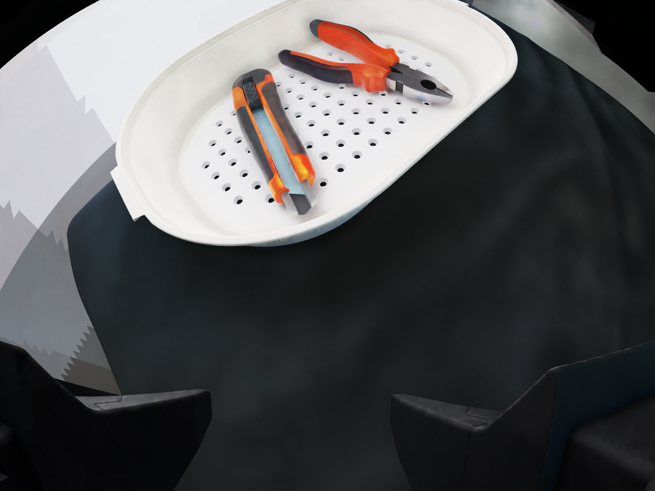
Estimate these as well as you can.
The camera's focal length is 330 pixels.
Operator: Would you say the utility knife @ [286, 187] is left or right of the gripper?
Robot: Left
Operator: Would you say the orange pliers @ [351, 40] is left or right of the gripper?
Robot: Right
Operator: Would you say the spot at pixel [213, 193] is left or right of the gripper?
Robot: Left
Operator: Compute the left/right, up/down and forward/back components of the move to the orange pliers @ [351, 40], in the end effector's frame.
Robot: 3.0 centimetres to the right, 25.0 centimetres up, 12.1 centimetres forward
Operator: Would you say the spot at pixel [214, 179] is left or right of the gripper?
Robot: Left
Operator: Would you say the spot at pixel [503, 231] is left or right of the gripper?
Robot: Right
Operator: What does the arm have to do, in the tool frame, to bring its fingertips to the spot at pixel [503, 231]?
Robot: 11.8 centimetres to the right, 7.3 centimetres up, 7.8 centimetres forward
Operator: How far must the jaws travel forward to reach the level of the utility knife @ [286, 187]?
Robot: 8.4 centimetres
